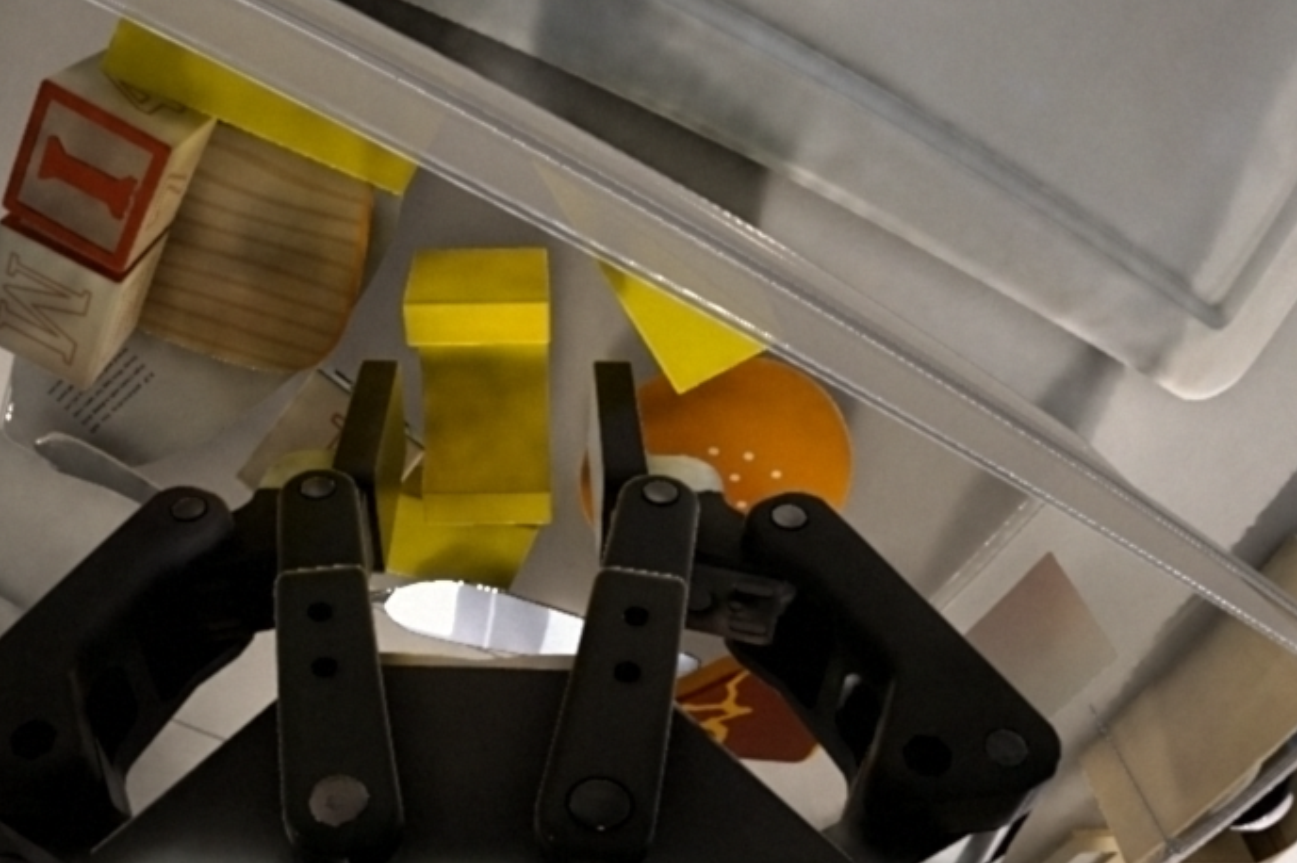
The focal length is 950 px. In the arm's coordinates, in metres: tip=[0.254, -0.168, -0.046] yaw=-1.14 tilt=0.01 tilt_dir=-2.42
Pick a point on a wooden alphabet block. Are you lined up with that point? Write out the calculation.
Wooden alphabet block: pixel (87, 142)
Going straight down, the gripper lands at: (500, 333)
Error right in the picture: about -0.077 m
Error up in the picture: about 0.051 m
Picture right, in the arm's axes = (cos(yaw), sin(yaw)) = (cos(-1.14), sin(-1.14)) = (0.418, -0.909)
Picture up, in the arm's axes = (-sin(yaw), cos(yaw)) = (0.909, 0.418)
Move = error right * picture right + error up * picture up = -0.077 * (0.418, -0.909) + 0.051 * (0.909, 0.418) = (0.014, 0.091) m
New position = tip + move = (0.254, -0.168) + (0.014, 0.091) = (0.268, -0.077) m
Length of the move = sqrt(0.014^2 + 0.091^2) = 0.092 m
Lined up (within 0.02 m)? 0.092 >= 0.02, so no
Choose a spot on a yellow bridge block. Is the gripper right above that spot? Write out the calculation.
Yellow bridge block: pixel (472, 413)
Going straight down, the gripper lands at: (500, 333)
Error right in the picture: about -0.007 m
Error up in the picture: about -0.027 m
Picture right, in the arm's axes = (cos(yaw), sin(yaw)) = (cos(-1.14), sin(-1.14)) = (0.418, -0.909)
Picture up, in the arm's axes = (-sin(yaw), cos(yaw)) = (0.909, 0.418)
Move = error right * picture right + error up * picture up = -0.007 * (0.418, -0.909) + (-0.027) * (0.909, 0.418) = (-0.027, -0.005) m
New position = tip + move = (0.254, -0.168) + (-0.027, -0.005) = (0.227, -0.173) m
Length of the move = sqrt((-0.027)^2 + (-0.005)^2) = 0.027 m
Lined up (within 0.02 m)? 0.027 >= 0.02, so no
